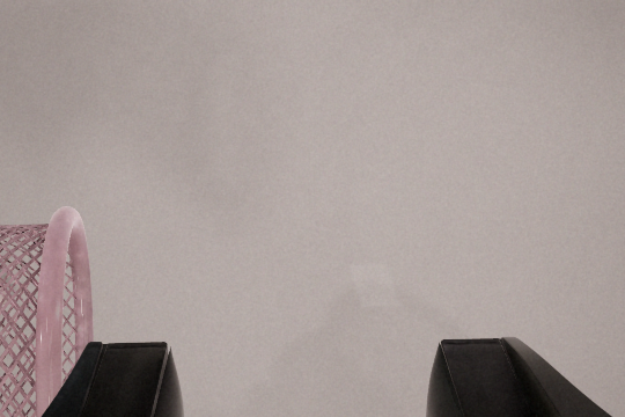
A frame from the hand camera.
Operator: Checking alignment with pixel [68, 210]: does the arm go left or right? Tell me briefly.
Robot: Left.
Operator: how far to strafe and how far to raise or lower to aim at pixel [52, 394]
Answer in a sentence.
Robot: You'd go 5.8 centimetres to the left and 3.8 centimetres down.
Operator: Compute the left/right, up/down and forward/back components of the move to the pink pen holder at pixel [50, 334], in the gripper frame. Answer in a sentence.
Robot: In gripper coordinates, the offset from the fingertips to the pink pen holder at pixel [50, 334] is 5.9 centimetres to the left, 2.6 centimetres down and 5.9 centimetres forward.
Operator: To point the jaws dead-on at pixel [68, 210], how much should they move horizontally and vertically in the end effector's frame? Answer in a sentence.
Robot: In gripper coordinates, pointing the fingers straight at pixel [68, 210] calls for a shift of 6.4 centimetres to the left and 1.2 centimetres down.
